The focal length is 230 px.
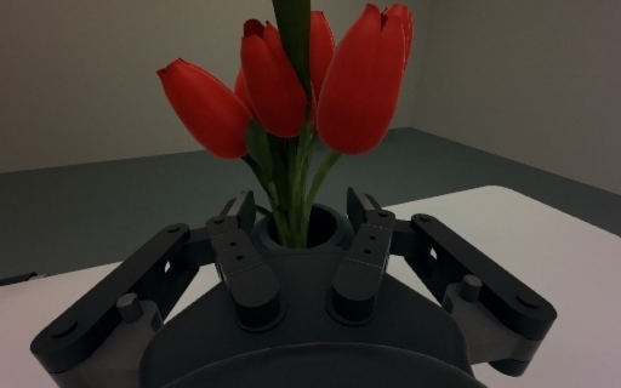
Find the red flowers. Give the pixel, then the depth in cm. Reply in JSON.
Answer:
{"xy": [283, 68], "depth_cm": 9.7}

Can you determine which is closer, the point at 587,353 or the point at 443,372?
the point at 443,372

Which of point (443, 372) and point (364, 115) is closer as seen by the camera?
point (443, 372)

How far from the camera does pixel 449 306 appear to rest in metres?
0.075

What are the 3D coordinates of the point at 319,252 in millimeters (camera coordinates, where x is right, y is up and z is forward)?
(4, -23, 87)

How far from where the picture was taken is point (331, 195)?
211.0cm

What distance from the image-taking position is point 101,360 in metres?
0.058

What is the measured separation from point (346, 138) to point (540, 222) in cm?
61.0

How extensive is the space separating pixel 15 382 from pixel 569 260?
79.5cm

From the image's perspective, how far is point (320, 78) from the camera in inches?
4.87

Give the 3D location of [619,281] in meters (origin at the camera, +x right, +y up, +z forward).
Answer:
(0.470, -0.134, 0.343)

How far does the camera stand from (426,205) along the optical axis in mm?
546

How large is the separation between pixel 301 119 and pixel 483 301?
0.103m

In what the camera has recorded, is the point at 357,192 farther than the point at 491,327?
Yes

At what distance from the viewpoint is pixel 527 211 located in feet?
1.670

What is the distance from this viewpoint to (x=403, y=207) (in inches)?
21.26

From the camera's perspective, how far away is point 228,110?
112 millimetres

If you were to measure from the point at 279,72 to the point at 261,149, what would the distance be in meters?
0.038
